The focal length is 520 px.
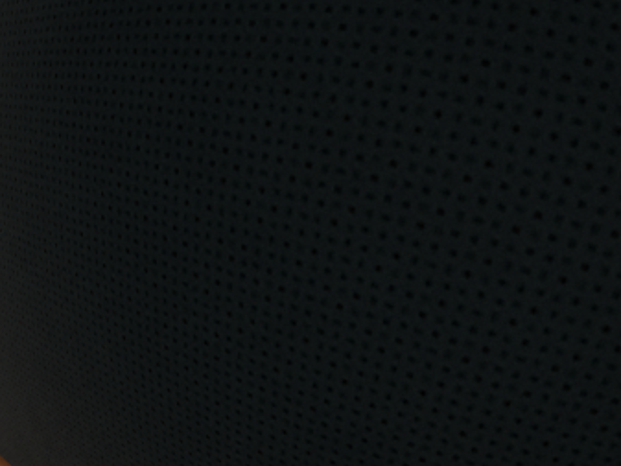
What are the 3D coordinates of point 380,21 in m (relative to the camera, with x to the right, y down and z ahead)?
(0.105, -0.337, 0.766)

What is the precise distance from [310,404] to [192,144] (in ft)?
1.858

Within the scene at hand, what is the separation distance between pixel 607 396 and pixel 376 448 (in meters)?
0.454

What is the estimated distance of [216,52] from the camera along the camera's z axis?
921mm

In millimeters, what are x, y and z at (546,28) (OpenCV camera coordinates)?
(334, -301, 650)

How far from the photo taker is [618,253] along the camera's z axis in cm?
66.7

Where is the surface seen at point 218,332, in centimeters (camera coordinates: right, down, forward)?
(-19.7, 20.9, 106.7)

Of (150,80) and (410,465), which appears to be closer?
(410,465)

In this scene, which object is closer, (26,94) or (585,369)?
(585,369)

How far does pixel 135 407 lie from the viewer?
1.287 meters

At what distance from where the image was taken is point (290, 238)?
0.930m

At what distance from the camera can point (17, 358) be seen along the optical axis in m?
1.581

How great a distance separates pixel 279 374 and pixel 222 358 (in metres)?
0.144

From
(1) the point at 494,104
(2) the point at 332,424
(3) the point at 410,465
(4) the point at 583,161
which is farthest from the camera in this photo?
(2) the point at 332,424

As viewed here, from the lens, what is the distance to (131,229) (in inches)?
44.37

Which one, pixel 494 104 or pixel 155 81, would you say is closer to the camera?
pixel 494 104

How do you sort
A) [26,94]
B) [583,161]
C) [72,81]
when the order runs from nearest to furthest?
1. [583,161]
2. [72,81]
3. [26,94]

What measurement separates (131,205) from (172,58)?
1.115ft

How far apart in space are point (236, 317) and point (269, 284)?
0.393 feet

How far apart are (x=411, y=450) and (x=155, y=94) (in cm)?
87.4

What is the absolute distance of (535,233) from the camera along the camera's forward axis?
72.3 centimetres

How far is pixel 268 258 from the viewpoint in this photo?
96.3 centimetres

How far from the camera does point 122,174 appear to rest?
1.105 meters
